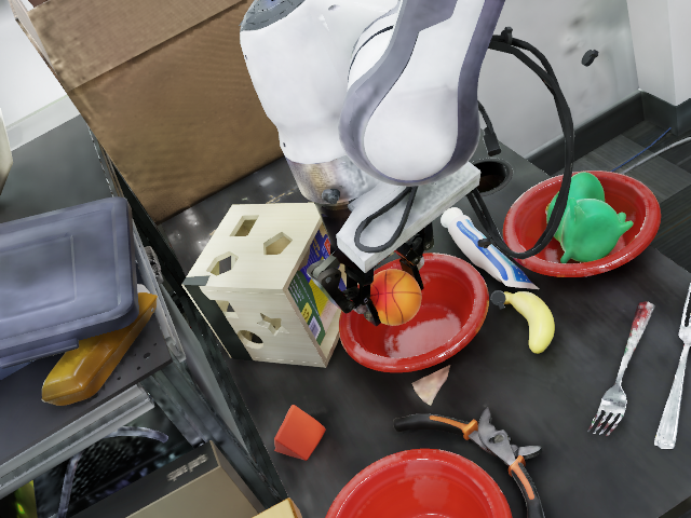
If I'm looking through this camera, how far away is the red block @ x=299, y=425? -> around 0.842 metres
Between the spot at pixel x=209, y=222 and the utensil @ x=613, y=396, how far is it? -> around 0.708 metres
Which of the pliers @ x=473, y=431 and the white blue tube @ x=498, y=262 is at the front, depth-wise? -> the pliers
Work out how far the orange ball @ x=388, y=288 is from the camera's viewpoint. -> around 0.789 metres
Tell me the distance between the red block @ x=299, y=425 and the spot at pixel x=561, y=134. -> around 1.537 metres
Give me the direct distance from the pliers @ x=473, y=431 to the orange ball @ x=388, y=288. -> around 0.169 metres
